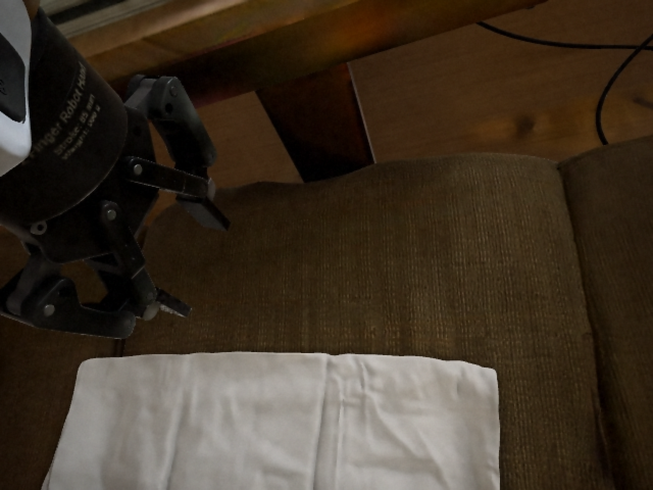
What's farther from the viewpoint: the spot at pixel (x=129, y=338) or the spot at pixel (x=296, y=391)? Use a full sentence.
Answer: Comparing the spot at pixel (x=129, y=338) with the spot at pixel (x=296, y=391), the object at greater depth is the spot at pixel (x=129, y=338).
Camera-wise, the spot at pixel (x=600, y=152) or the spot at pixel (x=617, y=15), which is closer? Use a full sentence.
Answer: Measured from the camera, the closer of the spot at pixel (x=600, y=152) and the spot at pixel (x=617, y=15) is the spot at pixel (x=600, y=152).
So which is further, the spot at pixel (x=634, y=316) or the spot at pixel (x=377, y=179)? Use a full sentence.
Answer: When the spot at pixel (x=634, y=316) and the spot at pixel (x=377, y=179) are compared by camera distance, the farther is the spot at pixel (x=377, y=179).
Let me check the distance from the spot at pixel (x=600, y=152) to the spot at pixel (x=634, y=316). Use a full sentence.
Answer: distance from the spot at pixel (x=600, y=152) to the spot at pixel (x=634, y=316) is roughly 0.188 m
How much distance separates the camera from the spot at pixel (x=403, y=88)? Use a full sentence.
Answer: The estimated depth of the spot at pixel (x=403, y=88) from the camera is 1.244 m.
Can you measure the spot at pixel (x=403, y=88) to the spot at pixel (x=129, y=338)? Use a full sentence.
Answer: From the spot at pixel (x=403, y=88) to the spot at pixel (x=129, y=338) it is 0.997 m.
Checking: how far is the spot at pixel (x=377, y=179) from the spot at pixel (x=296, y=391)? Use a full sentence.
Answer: Measured in 3D, the distance from the spot at pixel (x=377, y=179) to the spot at pixel (x=296, y=391) is 0.258 m.
